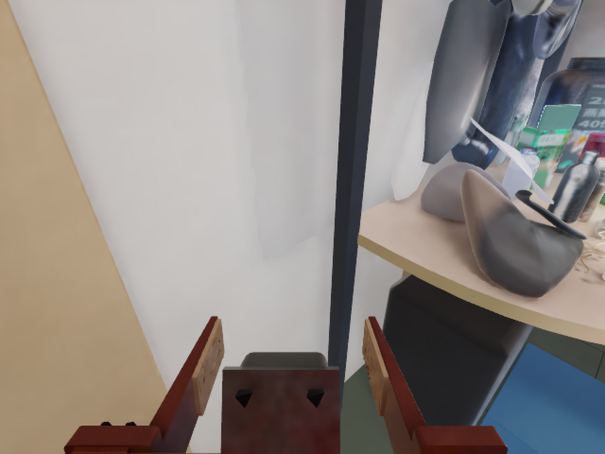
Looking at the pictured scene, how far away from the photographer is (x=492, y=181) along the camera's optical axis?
0.636 m

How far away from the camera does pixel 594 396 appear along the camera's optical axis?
1037mm

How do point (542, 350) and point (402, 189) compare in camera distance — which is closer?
point (402, 189)

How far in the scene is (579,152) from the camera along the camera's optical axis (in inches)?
31.48

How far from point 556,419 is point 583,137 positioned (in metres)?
0.887

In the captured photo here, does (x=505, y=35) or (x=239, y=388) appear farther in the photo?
(x=505, y=35)

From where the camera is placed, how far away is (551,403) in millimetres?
1019

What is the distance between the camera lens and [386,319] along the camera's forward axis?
85.2 centimetres

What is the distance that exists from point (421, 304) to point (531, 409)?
681mm

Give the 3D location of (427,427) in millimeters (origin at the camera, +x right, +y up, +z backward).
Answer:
(39, -63, -93)

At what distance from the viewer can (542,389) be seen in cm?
106.2

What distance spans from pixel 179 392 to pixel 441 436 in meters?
0.092

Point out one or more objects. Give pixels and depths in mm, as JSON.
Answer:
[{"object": "dark grey bottle", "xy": [568, 194], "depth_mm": 566}]

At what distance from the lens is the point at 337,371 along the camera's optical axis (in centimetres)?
6.9

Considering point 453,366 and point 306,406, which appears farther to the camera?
point 453,366

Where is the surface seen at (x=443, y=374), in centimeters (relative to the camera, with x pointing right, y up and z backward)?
(35.6, -37.0, -75.3)

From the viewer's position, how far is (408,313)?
773 millimetres

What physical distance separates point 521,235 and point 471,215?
2.96 inches
